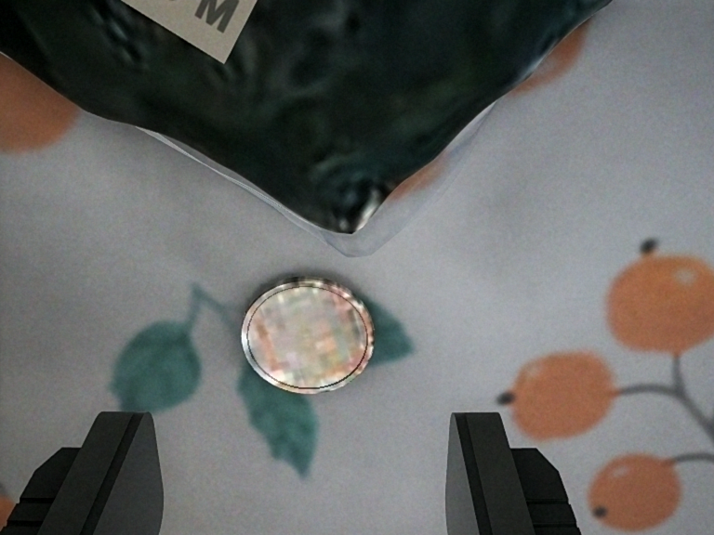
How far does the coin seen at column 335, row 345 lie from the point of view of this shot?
5.8 inches.

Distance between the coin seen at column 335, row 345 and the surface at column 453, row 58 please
2.5 inches.

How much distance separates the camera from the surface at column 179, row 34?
4.0 inches.

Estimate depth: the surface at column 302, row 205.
4.8 inches.

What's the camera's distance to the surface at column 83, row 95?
4.4 inches.

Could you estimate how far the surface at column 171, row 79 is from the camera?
4.2 inches.

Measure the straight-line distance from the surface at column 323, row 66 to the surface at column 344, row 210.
1.0 inches.

